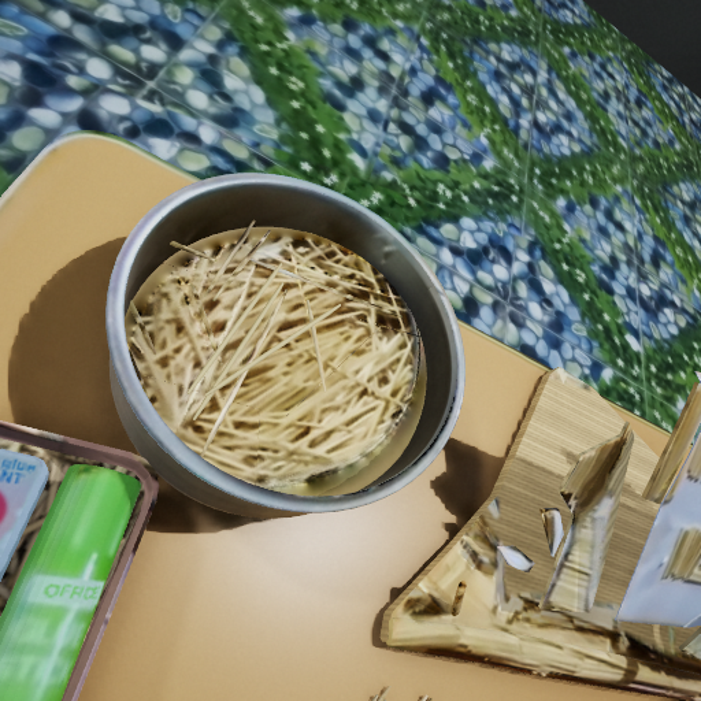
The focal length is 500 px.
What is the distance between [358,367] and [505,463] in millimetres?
97

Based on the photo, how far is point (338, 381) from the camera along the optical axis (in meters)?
0.18

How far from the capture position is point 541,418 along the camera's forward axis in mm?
249

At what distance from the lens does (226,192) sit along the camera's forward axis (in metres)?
0.17

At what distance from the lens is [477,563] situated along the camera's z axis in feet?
0.65

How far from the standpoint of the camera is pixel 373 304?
0.630 ft

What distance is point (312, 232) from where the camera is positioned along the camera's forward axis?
20.0 cm

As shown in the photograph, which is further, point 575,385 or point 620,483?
point 575,385

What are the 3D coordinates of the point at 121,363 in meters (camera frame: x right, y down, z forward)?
(-0.057, 0.003, 0.125)

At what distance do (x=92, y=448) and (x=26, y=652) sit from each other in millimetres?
51

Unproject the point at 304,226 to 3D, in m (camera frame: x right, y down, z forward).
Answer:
(-0.018, -0.049, 0.197)

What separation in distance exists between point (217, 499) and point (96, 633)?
0.143ft

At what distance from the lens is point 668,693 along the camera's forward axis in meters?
0.22

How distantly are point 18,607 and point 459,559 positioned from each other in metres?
0.15

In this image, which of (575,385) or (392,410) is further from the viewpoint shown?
(575,385)

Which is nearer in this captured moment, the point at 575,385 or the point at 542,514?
the point at 542,514

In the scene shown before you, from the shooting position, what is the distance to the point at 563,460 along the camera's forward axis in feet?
0.80
